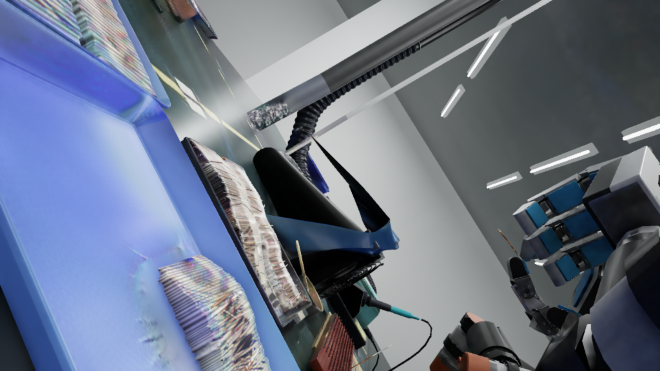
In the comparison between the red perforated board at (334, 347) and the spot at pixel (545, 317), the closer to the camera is the spot at pixel (545, 317).
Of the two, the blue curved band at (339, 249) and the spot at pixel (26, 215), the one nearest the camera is the spot at pixel (26, 215).
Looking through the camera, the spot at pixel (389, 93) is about 147 cm away.
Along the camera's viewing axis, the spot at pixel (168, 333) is 29 cm out.
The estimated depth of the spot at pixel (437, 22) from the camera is 149 cm.
